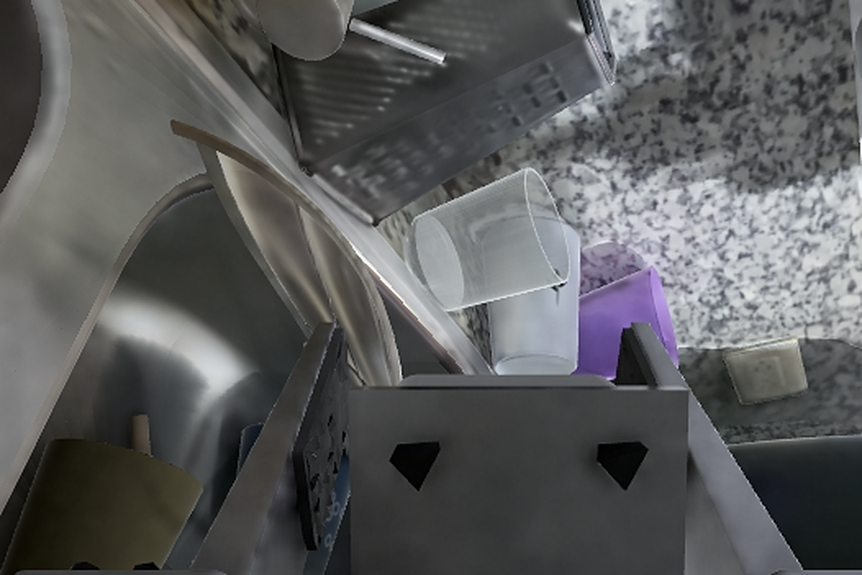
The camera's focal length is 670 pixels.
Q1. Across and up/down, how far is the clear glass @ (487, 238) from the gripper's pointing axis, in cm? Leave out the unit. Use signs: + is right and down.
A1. (+1, +8)

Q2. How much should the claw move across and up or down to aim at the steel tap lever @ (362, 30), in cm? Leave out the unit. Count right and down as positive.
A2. (-5, -5)

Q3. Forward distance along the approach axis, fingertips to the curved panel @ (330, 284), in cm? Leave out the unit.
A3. 10

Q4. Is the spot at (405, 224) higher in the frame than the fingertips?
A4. yes

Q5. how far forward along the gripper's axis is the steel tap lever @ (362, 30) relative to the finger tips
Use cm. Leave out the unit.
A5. 20

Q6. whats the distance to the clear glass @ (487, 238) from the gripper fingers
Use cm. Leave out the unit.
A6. 29

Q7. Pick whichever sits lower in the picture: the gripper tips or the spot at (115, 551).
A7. the spot at (115, 551)

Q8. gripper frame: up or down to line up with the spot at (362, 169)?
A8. down

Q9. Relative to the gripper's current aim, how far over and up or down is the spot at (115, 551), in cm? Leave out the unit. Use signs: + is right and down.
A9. (-17, +17)

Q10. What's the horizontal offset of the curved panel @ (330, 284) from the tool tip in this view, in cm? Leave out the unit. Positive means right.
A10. -5

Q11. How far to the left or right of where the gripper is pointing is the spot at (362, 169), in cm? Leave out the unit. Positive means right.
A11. -6

